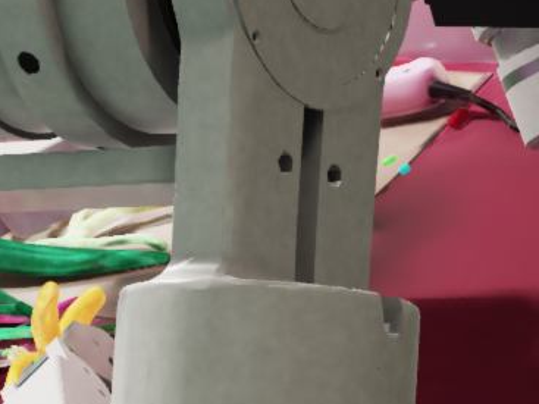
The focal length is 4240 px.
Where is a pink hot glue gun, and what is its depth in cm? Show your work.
Pixel: (419, 88)
Endpoints: (416, 60), (427, 108)
Size in pixels = √((427 − 416)² + (108 − 60)²) = 49 px
Actual size ≈ 2.7 cm
Distance = focal length × actual size / size in pixels = 4240 × 2.7 / 49 = 233.6 cm
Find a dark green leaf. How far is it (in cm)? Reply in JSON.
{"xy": [27, 256], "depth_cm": 231.4}
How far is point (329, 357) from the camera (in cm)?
126.2
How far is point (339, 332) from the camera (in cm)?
126.3
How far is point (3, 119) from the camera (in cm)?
136.7
